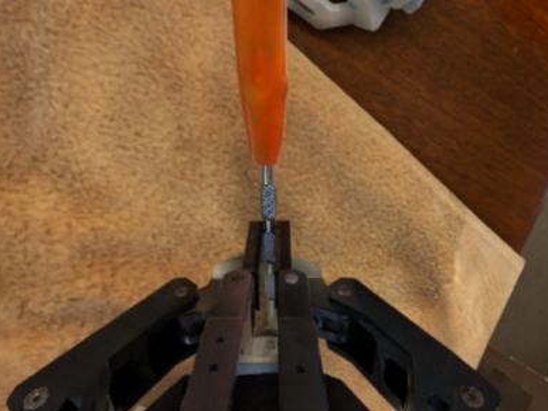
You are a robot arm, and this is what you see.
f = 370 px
The spot at (511,381) vs the spot at (476,336), which is nearer the lens?
spot at (476,336)

Tell me by how much the spot at (111,206) is farther from the camera than the spot at (356,301). [m] Number only.
0.089

What's the distance to the spot at (143,87) from the camera position (m)? Number only.
0.209

